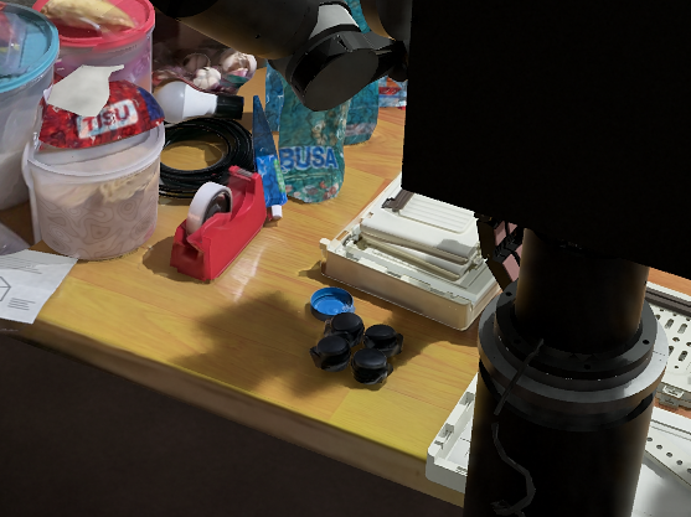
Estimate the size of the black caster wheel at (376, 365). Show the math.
Actual size ≈ 5.1 cm
Endpoints: (351, 365), (392, 365)
Size in pixels = 392 - 351 = 41 px
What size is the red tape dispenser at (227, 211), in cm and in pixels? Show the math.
Actual size ≈ 17.6 cm
Endpoints: (191, 277), (250, 171)
Size in pixels = √((250 - 191)² + (277 - 171)²) = 121 px
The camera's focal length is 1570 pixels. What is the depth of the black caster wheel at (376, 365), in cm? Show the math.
Depth = focal length × actual size / size in pixels = 1570 × 5.1 / 41 = 195.3 cm
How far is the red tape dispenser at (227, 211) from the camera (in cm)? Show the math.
Depth = focal length × actual size / size in pixels = 1570 × 17.6 / 121 = 228.4 cm
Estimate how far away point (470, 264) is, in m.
2.070
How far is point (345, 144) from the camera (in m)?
2.399
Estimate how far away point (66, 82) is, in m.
2.090
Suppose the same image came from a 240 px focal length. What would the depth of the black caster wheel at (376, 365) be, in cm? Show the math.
Depth = focal length × actual size / size in pixels = 240 × 5.1 / 41 = 29.9 cm
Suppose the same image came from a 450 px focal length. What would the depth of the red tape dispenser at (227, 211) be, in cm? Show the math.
Depth = focal length × actual size / size in pixels = 450 × 17.6 / 121 = 65.5 cm
